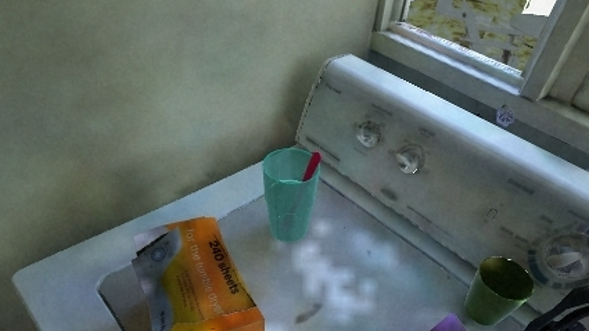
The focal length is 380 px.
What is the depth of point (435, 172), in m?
0.644
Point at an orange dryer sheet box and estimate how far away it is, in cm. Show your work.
Pixel: (201, 299)
Opposite edges: (151, 325), (245, 284)
Size in pixels = √((245 − 151)² + (325 − 284)²) = 103 px
True size ≈ 10.9 cm
Depth = focal length × true size ÷ size in pixels = 380 × 10.9 ÷ 103 = 40.2 cm
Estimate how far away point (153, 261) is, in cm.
46.3
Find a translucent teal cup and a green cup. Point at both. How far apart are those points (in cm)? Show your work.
Translucent teal cup: at (286, 184), depth ≈ 54.7 cm
Green cup: at (498, 274), depth ≈ 57.9 cm
Offset in the image plane ≈ 34.4 cm
Depth offset = 57.9 − 54.7 = 3.2 cm
Distance = √(offset in the image plane² + depth offset²) = √(34.4² + 3.2²) = 34.5 cm
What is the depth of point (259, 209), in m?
0.700
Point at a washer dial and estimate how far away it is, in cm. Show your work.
Pixel: (578, 255)
Opposite edges: (570, 234), (570, 276)
Size in pixels = 276 − 234 = 42 px
True size ≈ 6.1 cm
Depth = focal length × true size ÷ size in pixels = 380 × 6.1 ÷ 42 = 55.2 cm
